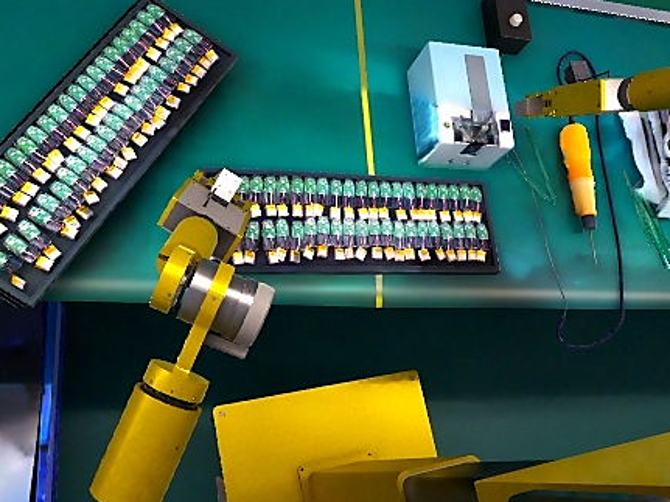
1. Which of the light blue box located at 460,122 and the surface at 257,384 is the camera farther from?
surface at 257,384
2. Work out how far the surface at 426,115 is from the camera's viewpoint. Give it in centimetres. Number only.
108.2
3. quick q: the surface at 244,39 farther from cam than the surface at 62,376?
No
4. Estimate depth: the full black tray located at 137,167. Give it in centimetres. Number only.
91.5
